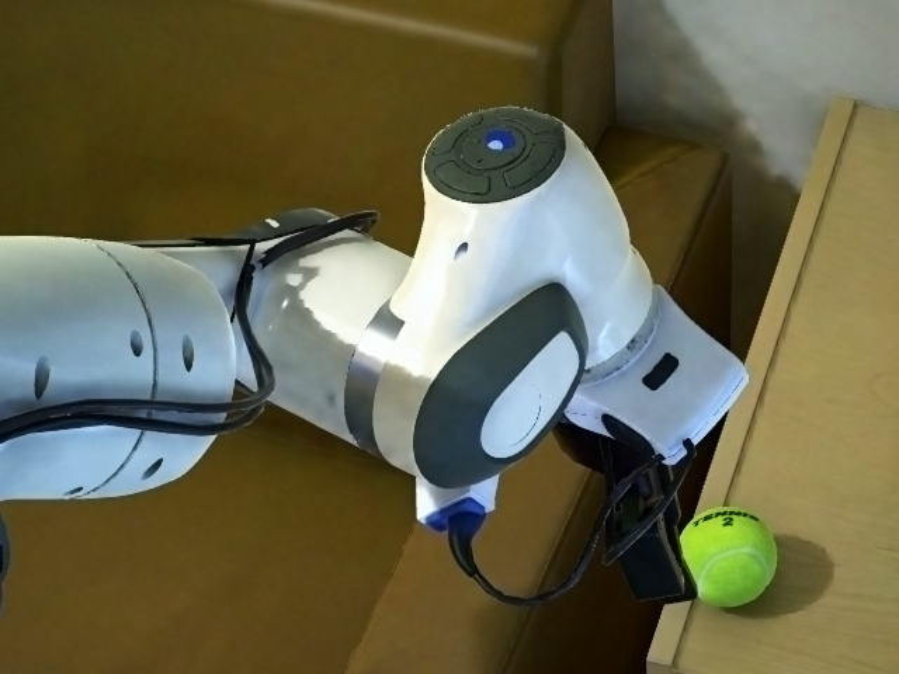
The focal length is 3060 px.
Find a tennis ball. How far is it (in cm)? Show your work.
Location: (725, 570)
Edges: (713, 508), (748, 600)
Size in pixels = sqrt((748 - 713)^2 + (600 - 508)^2) = 98 px
Real size ≈ 6.5 cm
Depth = focal length * real size / size in pixels = 3060 * 6.5 / 98 = 203.0 cm
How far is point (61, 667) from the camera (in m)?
2.373
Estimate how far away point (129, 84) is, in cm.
237.6
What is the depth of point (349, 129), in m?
2.325
